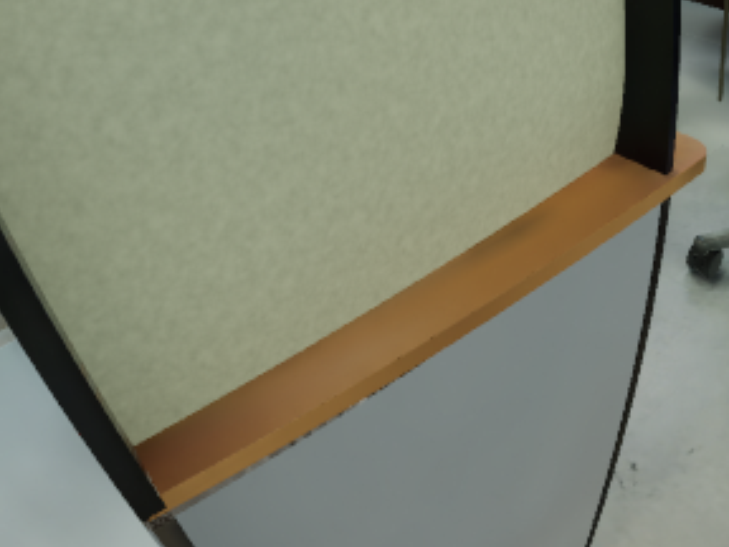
Of the surface at (158, 150) and the surface at (593, 110), which has the smaller depth? -> surface at (158, 150)
Note to self: check how much farther the surface at (725, 145) is from the camera than the surface at (302, 515). Give it in millimetres. Number only. -> 1175
Distance from the surface at (411, 355) to the surface at (302, 515)? Give it in millimetres. Number only. -> 93
Depth of the surface at (360, 383) from the viewer? Give it in millimetres. Number only. -> 276
between the surface at (411, 355) and the surface at (143, 487) which is further from camera -> surface at (411, 355)
I want to know how far the surface at (143, 487) is from the surface at (725, 145). Give it in millimetres. Number only. -> 1651
